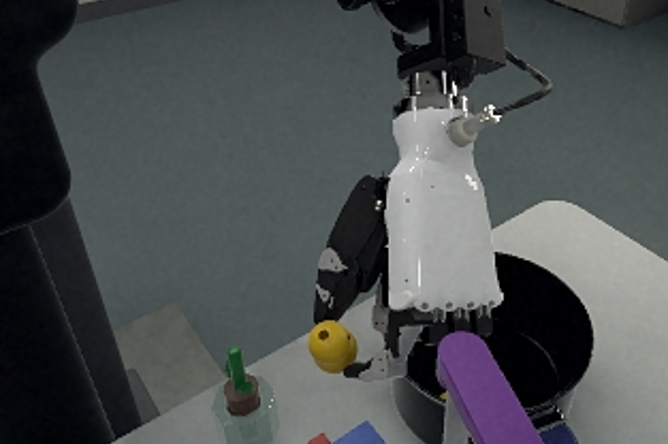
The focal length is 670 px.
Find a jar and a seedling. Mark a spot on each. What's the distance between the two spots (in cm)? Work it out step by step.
Jar: pixel (231, 438), depth ≈ 52.2 cm
Seedling: pixel (248, 395), depth ≈ 51.7 cm
Offset across the image ≈ 3.8 cm
Depth offset = 52.2 - 51.7 = 0.5 cm
Straight-line distance = √(offset across the image² + depth offset²) = √(3.8² + 0.5²) = 3.8 cm
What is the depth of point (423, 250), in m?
0.398
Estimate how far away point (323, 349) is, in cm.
41.7
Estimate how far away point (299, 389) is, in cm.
59.3
